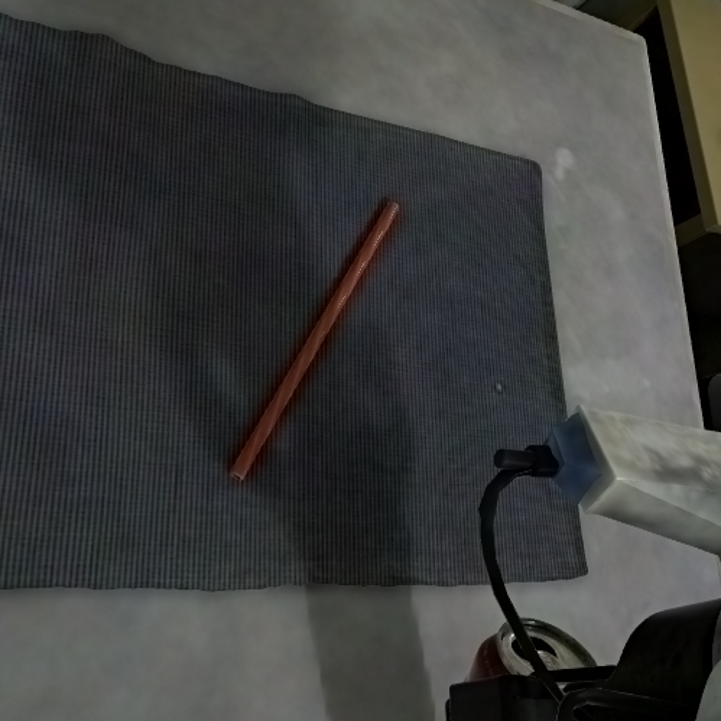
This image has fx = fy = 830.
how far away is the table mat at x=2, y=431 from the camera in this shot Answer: Around 437 millimetres.
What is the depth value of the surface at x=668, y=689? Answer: Around 294 millimetres.
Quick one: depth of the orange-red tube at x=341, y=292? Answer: Around 546 millimetres.
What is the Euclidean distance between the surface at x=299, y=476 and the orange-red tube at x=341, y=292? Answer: Around 123 millimetres.
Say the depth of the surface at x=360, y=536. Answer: Around 516 millimetres.
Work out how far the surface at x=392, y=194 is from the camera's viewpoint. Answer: Around 598 millimetres.
